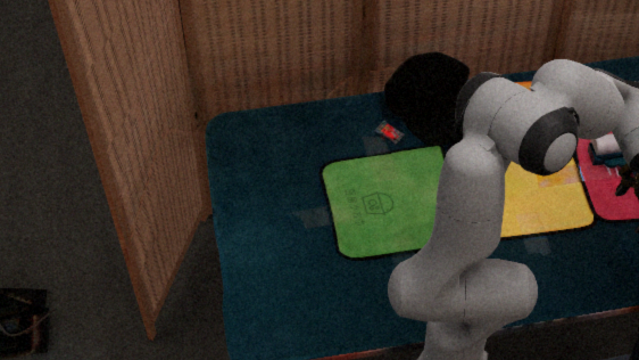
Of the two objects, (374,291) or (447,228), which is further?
(374,291)

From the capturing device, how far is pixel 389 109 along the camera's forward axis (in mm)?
2567

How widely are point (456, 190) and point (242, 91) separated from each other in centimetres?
140.3

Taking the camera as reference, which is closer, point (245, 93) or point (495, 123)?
point (495, 123)

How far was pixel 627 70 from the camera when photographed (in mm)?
2631

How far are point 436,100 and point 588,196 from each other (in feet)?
1.364

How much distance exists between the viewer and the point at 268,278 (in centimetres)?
226.6

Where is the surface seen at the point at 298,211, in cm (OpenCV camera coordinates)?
(-4.7, 7.1, 237.8)

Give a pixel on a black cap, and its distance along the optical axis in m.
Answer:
(423,96), 2.490 m

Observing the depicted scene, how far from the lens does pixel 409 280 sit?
1777 mm

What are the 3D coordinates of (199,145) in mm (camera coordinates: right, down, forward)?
(-348, -101, 3061)

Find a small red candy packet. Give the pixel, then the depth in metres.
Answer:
[386,128], 2.511 metres

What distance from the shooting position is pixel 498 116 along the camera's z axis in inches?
64.11

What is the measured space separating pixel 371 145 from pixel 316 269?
14.75 inches

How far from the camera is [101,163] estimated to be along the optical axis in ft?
7.921

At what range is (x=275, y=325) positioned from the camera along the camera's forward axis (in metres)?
2.193

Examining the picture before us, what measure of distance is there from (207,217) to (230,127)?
0.807 m

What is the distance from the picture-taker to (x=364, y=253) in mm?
2297

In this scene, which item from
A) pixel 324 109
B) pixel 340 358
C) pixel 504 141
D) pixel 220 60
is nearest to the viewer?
pixel 504 141
